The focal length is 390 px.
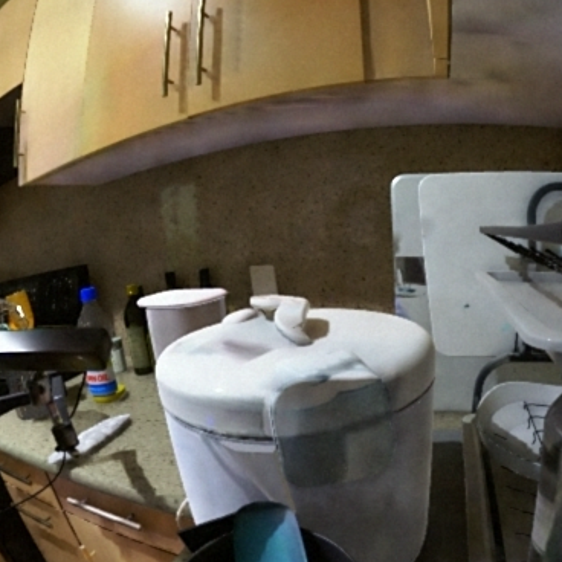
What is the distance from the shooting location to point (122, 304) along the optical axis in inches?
49.34

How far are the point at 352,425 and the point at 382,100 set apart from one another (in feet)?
2.101

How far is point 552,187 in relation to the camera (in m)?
0.445

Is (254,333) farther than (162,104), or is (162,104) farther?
(162,104)

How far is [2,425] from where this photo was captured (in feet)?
2.552

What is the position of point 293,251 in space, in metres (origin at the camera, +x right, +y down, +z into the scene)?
(0.032, -0.075, 0.996)

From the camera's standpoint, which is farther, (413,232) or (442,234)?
(413,232)

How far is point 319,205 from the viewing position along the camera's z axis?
37.57 inches

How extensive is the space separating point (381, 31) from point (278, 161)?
46.7 cm

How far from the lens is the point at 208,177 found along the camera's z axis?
106.4 centimetres

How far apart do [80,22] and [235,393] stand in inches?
42.79

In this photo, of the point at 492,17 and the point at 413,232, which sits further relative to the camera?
the point at 413,232

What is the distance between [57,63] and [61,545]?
1.227 metres

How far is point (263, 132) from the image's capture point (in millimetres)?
897

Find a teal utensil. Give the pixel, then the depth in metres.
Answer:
[261,524], 0.191 metres

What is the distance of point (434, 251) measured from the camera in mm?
541

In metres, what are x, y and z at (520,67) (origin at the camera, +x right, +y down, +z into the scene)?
(0.329, -0.339, 0.452)

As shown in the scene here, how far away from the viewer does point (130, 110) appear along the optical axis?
761 millimetres
